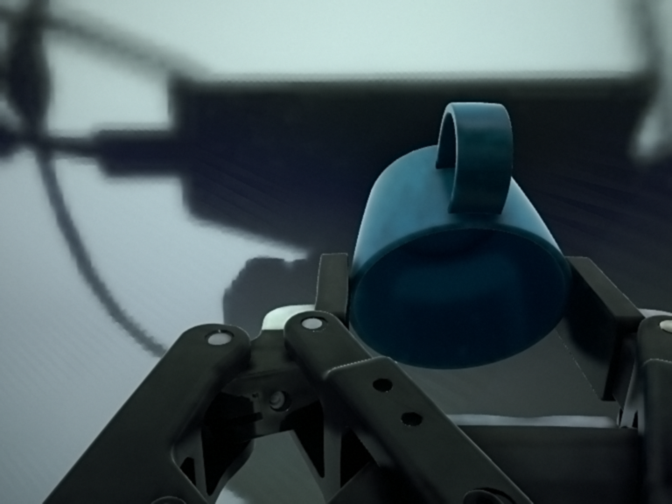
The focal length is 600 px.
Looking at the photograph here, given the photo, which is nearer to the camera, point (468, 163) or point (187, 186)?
point (468, 163)

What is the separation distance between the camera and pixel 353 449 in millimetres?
101

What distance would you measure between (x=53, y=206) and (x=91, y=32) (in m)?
0.06

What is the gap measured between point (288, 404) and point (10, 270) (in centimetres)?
15.5

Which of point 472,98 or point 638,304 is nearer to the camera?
point 472,98

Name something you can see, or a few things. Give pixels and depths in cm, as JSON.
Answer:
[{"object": "blue cup", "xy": [420, 259], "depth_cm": 19.9}]

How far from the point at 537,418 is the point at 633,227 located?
14.2cm

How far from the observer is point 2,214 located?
0.696 feet

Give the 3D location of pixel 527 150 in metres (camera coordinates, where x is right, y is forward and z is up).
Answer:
(0.064, 0.200, 0.034)

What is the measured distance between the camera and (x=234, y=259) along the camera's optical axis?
0.730 feet

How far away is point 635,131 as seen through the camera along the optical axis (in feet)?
0.64

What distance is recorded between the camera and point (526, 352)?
0.813 feet

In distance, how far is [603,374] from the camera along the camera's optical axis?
13.6 cm

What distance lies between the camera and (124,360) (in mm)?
249

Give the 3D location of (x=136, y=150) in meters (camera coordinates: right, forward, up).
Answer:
(-0.066, 0.199, 0.034)

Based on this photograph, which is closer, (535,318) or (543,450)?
(543,450)

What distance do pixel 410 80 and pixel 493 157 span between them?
65 millimetres

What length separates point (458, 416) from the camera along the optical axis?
10.0 centimetres
